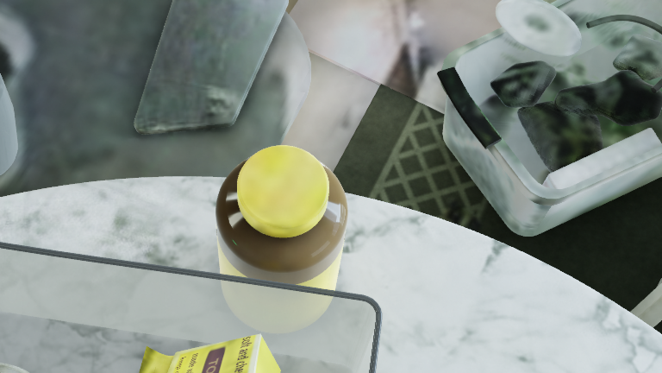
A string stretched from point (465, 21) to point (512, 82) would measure 24 cm.
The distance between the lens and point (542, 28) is 149 cm.
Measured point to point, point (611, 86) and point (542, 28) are 16 cm apart.
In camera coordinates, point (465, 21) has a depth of 175 cm.
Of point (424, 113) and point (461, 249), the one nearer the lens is point (461, 249).
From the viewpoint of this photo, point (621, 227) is 160 cm away.
